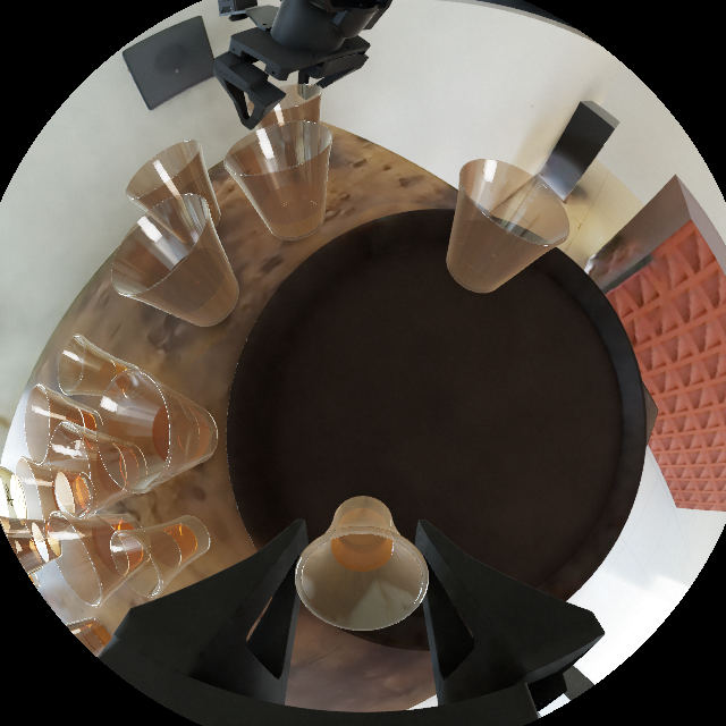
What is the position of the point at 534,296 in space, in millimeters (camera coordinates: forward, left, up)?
(202, -150, 58)

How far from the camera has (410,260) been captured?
0.207 meters

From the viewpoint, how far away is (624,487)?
14.7 cm

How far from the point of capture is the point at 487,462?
16.8 cm

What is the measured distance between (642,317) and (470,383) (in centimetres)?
146.3

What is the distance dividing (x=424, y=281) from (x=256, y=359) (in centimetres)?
13.6

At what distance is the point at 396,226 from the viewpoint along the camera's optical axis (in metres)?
0.197

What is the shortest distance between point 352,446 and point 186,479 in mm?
131

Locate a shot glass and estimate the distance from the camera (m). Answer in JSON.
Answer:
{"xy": [337, 565], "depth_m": 0.097}

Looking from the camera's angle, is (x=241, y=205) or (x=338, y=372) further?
(x=241, y=205)

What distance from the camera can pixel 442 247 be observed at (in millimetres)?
211

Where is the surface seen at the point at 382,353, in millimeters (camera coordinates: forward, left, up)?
(187, -14, 7)

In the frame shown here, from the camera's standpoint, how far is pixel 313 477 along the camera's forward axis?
6.54 inches

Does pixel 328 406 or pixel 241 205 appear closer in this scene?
pixel 328 406

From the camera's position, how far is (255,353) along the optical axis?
0.553ft

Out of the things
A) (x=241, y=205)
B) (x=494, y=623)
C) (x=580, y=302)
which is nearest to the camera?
(x=494, y=623)

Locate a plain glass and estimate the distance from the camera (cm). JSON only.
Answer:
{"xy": [509, 203], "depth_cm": 16.0}

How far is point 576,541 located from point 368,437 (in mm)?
210

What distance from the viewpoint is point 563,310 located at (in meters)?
0.199
